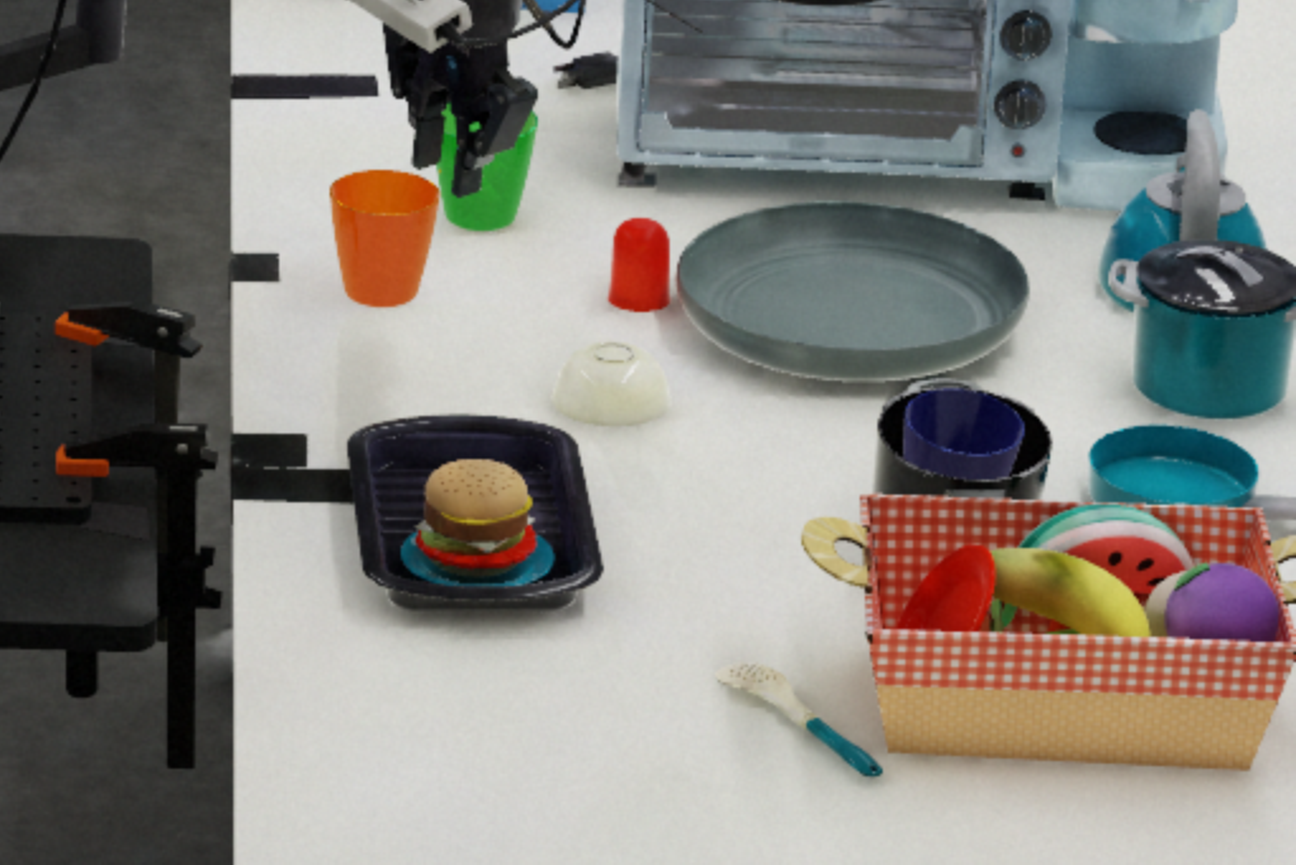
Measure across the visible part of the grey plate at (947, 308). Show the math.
Actual size ≈ 24.8 cm
Edges: (677, 290), (1029, 290)
Apparent size = 1029 - 677 = 352 px
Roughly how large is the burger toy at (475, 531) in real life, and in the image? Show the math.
Actual size ≈ 7.5 cm
Edges: (475, 459), (475, 575)
Apparent size = 575 - 459 = 116 px
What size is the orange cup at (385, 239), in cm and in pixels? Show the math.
Actual size ≈ 10.1 cm
Edges: (385, 169), (385, 306)
Apparent size = 306 - 169 = 137 px
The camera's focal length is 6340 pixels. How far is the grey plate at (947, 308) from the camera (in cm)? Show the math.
Distance = focal length · actual size / apparent size = 6340 · 24.8 / 352 = 446.7 cm
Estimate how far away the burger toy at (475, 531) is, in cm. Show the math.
Distance = focal length · actual size / apparent size = 6340 · 7.5 / 116 = 409.9 cm
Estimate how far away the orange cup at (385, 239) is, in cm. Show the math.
Distance = focal length · actual size / apparent size = 6340 · 10.1 / 137 = 467.4 cm
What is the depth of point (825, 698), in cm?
397.4
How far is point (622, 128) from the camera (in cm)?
464.2
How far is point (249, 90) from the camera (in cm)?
482.7
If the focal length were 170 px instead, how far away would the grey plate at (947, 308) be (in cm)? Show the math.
Distance = focal length · actual size / apparent size = 170 · 24.8 / 352 = 12.0 cm
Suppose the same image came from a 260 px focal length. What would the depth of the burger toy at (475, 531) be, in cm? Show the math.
Distance = focal length · actual size / apparent size = 260 · 7.5 / 116 = 16.8 cm
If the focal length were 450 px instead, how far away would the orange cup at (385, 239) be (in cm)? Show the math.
Distance = focal length · actual size / apparent size = 450 · 10.1 / 137 = 33.2 cm
